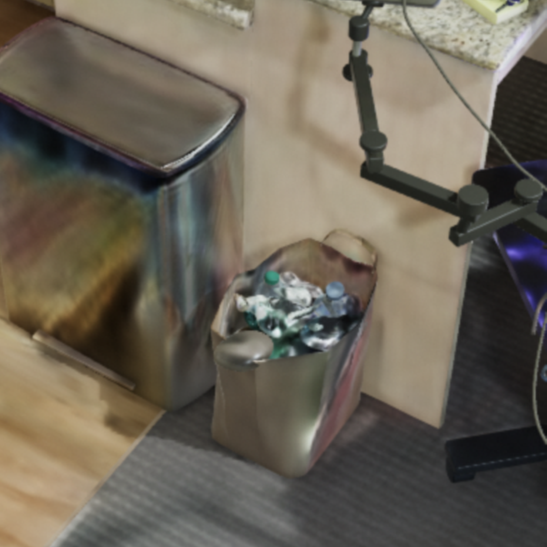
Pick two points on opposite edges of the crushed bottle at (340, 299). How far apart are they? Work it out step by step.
True span ≈ 8.5 cm
Edges: (315, 299), (360, 299)
Span in pixels = 360 − 315 = 45 px
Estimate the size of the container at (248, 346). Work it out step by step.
True span ≈ 10.1 cm
Edges: (215, 351), (272, 351)
Span in pixels = 272 − 215 = 57 px
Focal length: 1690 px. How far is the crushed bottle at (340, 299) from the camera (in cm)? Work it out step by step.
Distance from the camera = focal length × true span ÷ span in pixels = 1690 × 8.5 ÷ 45 = 319.2 cm
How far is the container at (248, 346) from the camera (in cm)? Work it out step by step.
Distance from the camera = focal length × true span ÷ span in pixels = 1690 × 10.1 ÷ 57 = 299.5 cm
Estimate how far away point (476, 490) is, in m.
3.248
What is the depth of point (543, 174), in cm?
279.1
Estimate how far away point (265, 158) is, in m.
3.177
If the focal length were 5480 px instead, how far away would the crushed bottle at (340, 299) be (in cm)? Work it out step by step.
Distance from the camera = focal length × true span ÷ span in pixels = 5480 × 8.5 ÷ 45 = 1035.1 cm
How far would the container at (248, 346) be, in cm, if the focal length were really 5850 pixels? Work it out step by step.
Distance from the camera = focal length × true span ÷ span in pixels = 5850 × 10.1 ÷ 57 = 1036.6 cm
